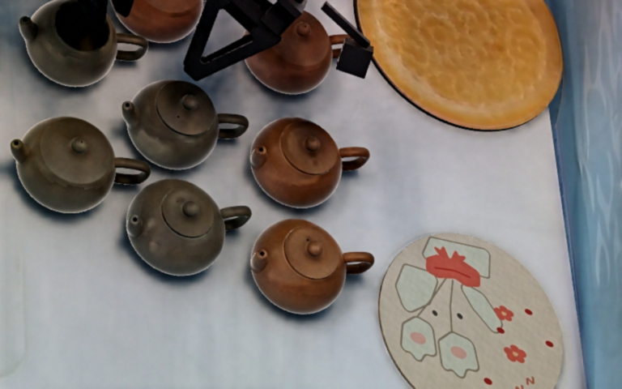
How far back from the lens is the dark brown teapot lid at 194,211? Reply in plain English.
Looking through the camera, the dark brown teapot lid at 194,211 is about 170 centimeters away.
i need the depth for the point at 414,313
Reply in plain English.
The range from the camera to the point at 414,313 is 180 centimeters.
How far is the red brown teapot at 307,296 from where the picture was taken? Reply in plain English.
From the lens, the red brown teapot at 307,296 is about 173 centimeters away.
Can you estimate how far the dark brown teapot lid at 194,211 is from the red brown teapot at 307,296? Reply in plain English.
The dark brown teapot lid at 194,211 lies at a distance from the red brown teapot at 307,296 of about 12 centimeters.
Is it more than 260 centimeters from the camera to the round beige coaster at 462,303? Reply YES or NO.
NO
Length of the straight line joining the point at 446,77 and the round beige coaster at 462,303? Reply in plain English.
The distance of the point at 446,77 from the round beige coaster at 462,303 is about 23 centimeters.
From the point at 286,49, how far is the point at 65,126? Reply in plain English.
The point at 286,49 and the point at 65,126 are 23 centimeters apart.
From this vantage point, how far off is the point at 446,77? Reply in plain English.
The depth of the point at 446,77 is 194 centimeters.
